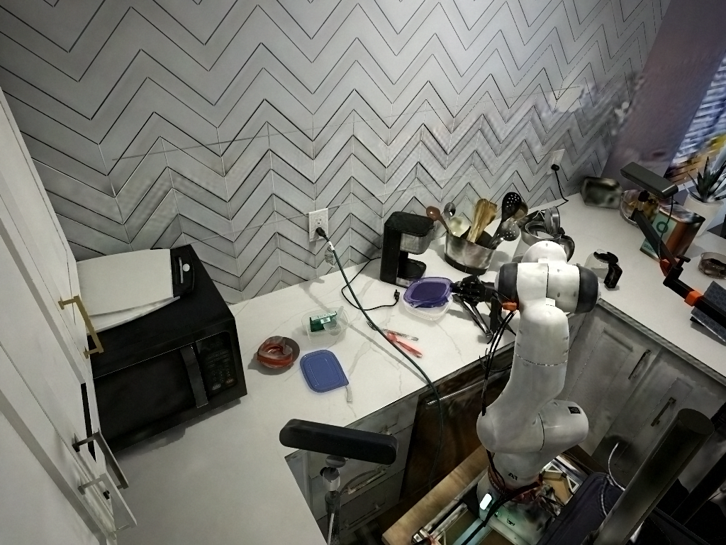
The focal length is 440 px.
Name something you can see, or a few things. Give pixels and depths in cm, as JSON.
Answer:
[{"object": "large cutting board", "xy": [124, 317], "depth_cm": 103.7}, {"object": "blue plastic lid", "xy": [319, 375], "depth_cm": 134.6}, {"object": "clear plastic container", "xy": [441, 311], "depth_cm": 161.6}, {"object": "teal cable", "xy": [320, 230], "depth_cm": 158.2}]

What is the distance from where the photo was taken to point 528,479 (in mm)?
1066

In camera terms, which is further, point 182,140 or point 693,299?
point 182,140

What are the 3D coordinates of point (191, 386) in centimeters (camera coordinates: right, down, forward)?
(-43.8, 29.0, 112.0)

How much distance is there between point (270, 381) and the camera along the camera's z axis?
132.9 centimetres

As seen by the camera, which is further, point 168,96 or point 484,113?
point 484,113

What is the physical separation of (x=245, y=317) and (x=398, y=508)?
3.679 ft

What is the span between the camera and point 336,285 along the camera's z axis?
67.31 inches

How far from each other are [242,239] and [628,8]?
1869 mm

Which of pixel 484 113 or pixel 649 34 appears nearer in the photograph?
pixel 484 113

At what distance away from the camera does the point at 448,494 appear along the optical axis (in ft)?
4.164

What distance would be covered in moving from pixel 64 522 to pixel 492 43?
174.1 centimetres

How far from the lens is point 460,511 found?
47.07 inches

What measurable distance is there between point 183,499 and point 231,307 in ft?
2.234

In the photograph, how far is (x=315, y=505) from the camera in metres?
1.434

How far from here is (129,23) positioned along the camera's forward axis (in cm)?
100.1

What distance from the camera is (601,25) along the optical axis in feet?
5.994

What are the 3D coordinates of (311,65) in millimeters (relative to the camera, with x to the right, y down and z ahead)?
(-149, -600, 1275)
